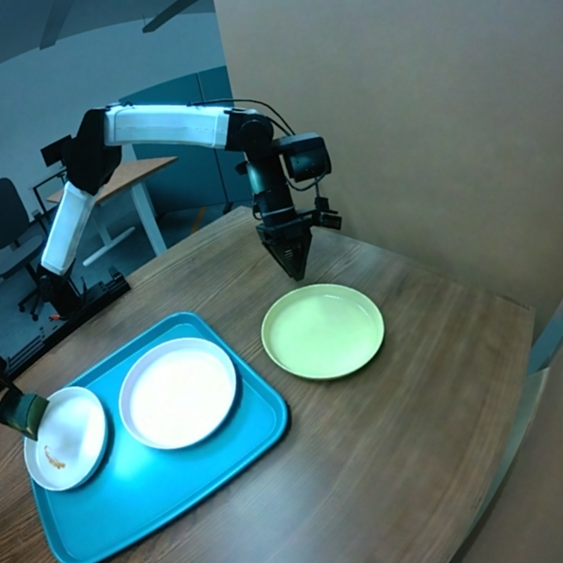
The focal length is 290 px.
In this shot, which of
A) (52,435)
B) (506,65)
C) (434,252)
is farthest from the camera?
(434,252)

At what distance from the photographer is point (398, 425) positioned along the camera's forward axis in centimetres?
31.0

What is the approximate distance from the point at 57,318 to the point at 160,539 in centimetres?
51.3

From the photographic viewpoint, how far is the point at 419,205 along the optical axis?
0.48m

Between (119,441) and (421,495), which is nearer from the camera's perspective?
(421,495)

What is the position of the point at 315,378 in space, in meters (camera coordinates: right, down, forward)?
(0.045, 0.128, 0.364)

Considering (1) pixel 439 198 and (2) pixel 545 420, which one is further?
(1) pixel 439 198

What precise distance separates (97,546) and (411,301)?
60.5cm

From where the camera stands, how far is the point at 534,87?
216mm

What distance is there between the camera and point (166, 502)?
0.26m

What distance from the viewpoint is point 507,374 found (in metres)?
0.32

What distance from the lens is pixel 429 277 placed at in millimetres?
502

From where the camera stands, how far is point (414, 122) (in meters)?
0.39

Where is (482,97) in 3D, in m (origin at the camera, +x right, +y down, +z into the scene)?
(0.287, -0.262, 0.284)

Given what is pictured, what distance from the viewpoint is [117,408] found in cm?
36.9

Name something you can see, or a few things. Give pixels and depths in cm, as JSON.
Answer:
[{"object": "white plate", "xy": [69, 421], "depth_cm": 34.6}, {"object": "green sponge", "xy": [28, 415], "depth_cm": 24.1}]

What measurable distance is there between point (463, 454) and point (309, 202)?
0.59 meters

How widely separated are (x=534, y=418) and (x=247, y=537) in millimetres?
436
